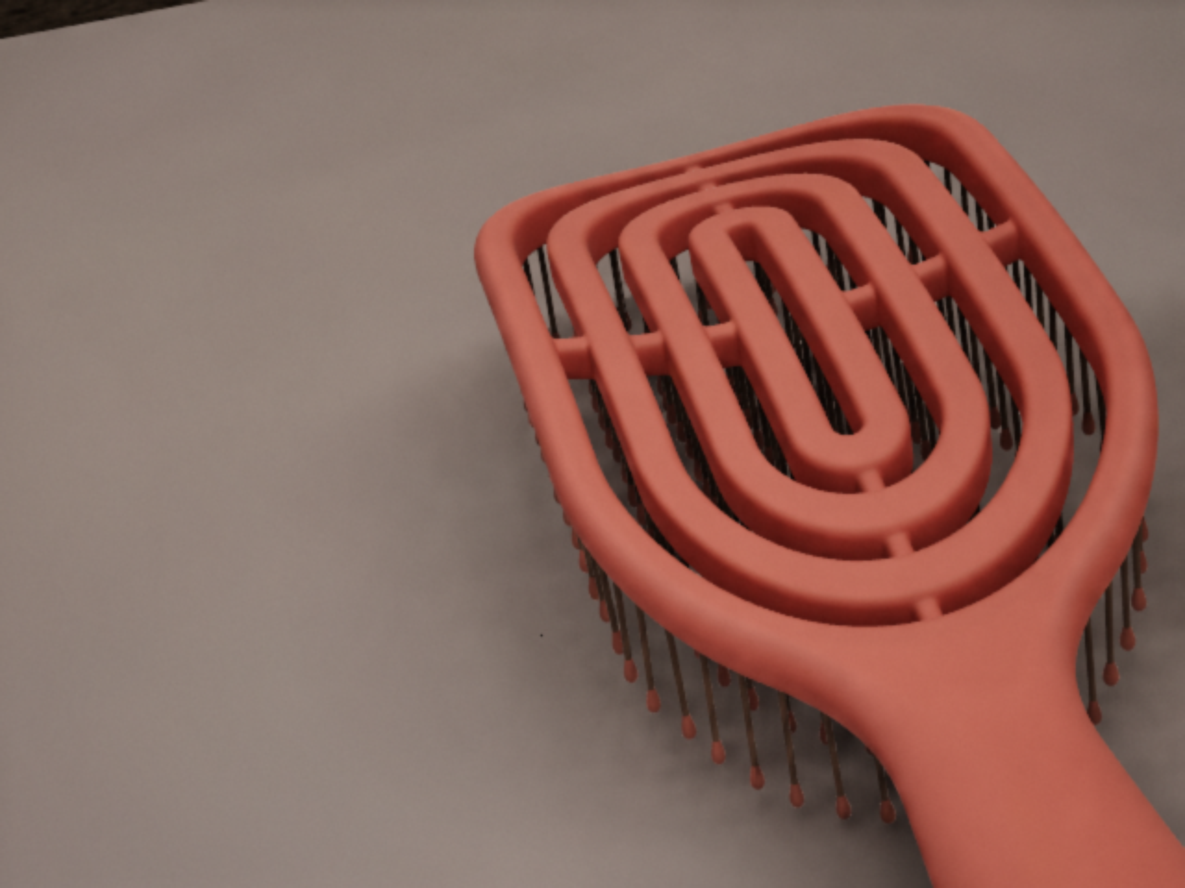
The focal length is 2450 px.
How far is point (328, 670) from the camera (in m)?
0.317
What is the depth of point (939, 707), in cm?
26.1
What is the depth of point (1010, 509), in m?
0.280
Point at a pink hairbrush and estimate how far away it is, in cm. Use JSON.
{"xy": [976, 757], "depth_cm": 25.4}
